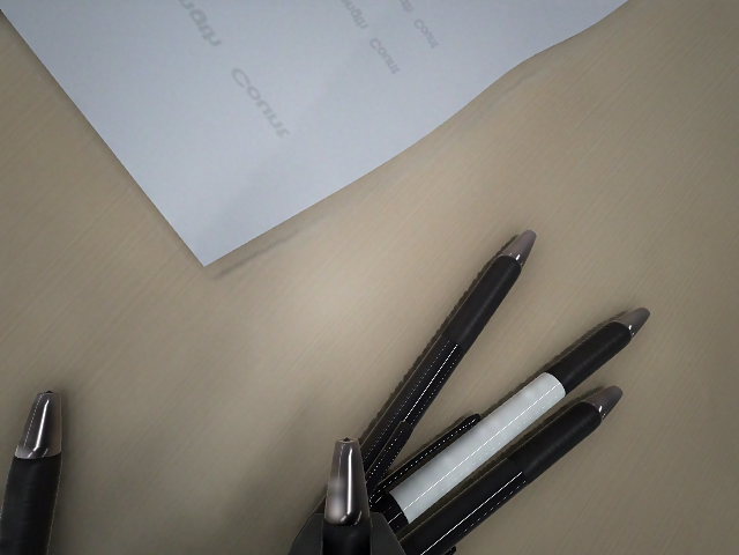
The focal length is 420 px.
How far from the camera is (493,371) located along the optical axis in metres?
0.155

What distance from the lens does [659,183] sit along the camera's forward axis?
19.0cm

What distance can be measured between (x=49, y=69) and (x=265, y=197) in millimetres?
70

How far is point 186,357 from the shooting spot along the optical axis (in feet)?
0.412

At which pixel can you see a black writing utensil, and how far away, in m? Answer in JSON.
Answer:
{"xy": [397, 431], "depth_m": 0.127}

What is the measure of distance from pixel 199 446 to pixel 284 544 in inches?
1.56

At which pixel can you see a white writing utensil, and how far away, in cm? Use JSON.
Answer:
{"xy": [602, 345], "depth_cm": 15.7}

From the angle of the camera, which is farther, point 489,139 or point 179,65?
point 489,139

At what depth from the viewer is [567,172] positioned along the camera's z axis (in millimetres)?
176

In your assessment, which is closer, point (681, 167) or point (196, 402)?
point (196, 402)

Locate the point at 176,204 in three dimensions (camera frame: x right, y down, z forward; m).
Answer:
(-0.059, -0.022, 0.128)

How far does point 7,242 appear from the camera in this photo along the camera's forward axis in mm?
116

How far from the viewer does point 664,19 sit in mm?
204

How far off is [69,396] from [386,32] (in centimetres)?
15.8

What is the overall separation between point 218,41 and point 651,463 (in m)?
0.226

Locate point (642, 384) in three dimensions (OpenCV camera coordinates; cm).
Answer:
(11.3, 4.4, 17.4)

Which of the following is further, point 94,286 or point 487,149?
point 487,149

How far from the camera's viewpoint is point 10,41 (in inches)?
4.81

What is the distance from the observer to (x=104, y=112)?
0.410 ft
